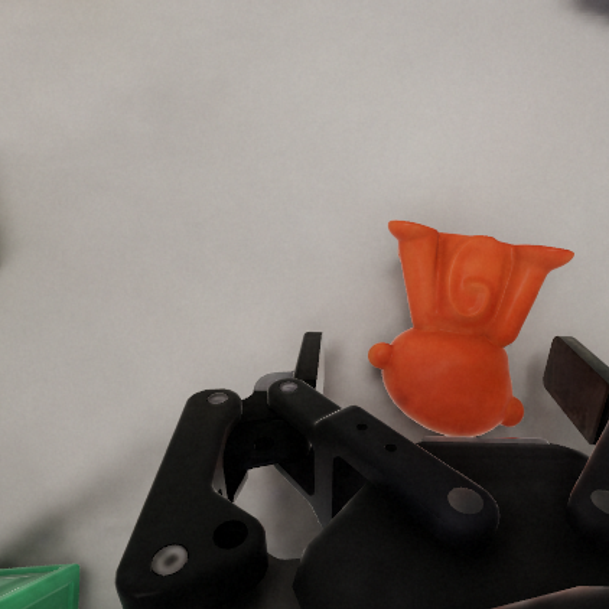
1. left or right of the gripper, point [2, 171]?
From the hand's current position, point [2, 171] is to the left.
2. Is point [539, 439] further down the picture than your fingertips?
Yes.
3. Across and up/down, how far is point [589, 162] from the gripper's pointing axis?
The sideways and vertical offset from the gripper's axis to point [589, 162] is 8.6 cm right and 6.2 cm up.
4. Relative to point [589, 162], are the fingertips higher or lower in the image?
In the image, the fingertips appear lower than point [589, 162].
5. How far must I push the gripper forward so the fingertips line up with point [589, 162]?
For the fingertips to be even with point [589, 162], the arm must advance 7.6 cm.
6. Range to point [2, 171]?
Along the camera's viewing axis, point [2, 171] is 20.5 cm out.
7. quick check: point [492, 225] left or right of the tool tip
Point [492, 225] is positioned to the gripper's right.
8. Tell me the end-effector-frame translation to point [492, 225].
In the gripper frame, the offset from the fingertips to point [492, 225] is 3.6 cm right, 3.6 cm up and 5.3 cm forward.
